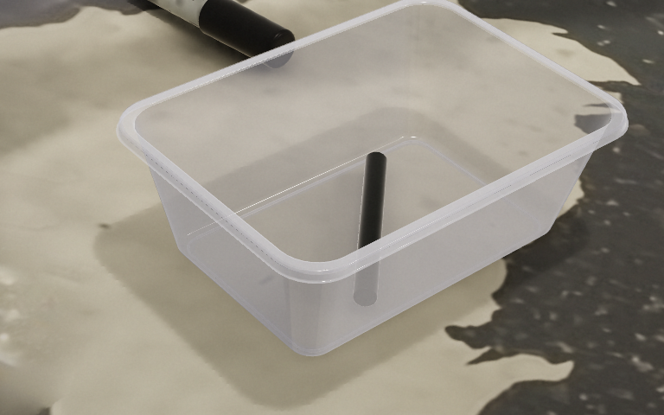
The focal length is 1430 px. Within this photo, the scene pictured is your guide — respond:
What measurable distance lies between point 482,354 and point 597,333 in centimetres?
4.5

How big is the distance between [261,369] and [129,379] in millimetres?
45

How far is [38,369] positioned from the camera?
1.602ft

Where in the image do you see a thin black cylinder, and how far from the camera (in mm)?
[371,226], 543 mm

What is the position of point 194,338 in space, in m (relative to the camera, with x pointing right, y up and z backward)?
(-0.049, -0.046, -0.505)

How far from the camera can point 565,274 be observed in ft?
1.784

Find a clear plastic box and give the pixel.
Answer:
(236, 181)

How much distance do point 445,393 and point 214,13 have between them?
24.0cm

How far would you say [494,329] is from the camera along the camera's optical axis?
1.695 ft

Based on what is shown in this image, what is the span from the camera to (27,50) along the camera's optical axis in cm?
65.0

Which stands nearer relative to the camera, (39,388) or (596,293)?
(39,388)

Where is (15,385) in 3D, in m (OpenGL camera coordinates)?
(-0.106, -0.060, -0.482)

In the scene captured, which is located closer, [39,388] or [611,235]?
[39,388]

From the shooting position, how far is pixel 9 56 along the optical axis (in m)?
0.645

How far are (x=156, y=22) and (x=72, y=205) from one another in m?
0.144

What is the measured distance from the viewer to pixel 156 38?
0.664 m

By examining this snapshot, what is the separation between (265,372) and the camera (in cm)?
49.3

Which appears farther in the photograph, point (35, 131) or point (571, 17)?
point (571, 17)

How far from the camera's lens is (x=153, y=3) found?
68.9 centimetres
